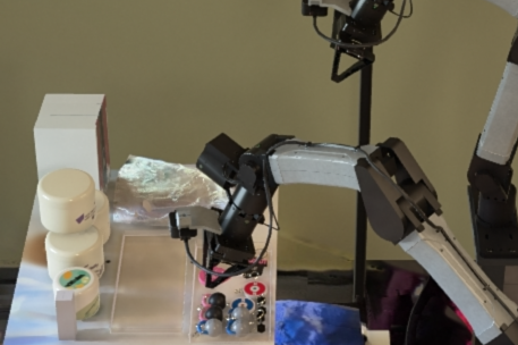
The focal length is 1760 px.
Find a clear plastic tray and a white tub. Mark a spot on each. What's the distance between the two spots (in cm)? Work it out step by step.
Clear plastic tray: pixel (150, 297), depth ≈ 280.8 cm
White tub: pixel (59, 203), depth ≈ 278.2 cm
Offset in the image plane ≈ 20.6 cm
Depth offset = 280.8 - 278.2 = 2.6 cm
Distance = √(offset in the image plane² + depth offset²) = √(20.6² + 2.6²) = 20.8 cm
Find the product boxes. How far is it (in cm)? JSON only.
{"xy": [95, 109], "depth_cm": 294.4}
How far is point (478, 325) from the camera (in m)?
2.548
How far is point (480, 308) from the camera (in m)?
2.536
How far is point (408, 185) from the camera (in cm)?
256.2
